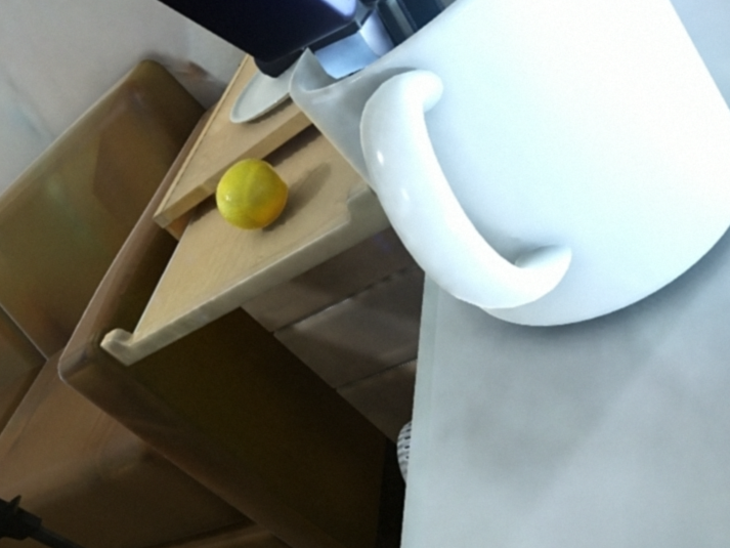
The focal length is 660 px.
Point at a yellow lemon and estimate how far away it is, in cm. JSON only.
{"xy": [256, 207], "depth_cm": 62.3}
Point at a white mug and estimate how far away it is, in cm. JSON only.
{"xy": [482, 125], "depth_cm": 15.0}
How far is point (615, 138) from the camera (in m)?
0.152
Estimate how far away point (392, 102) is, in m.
0.134
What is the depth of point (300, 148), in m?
0.757
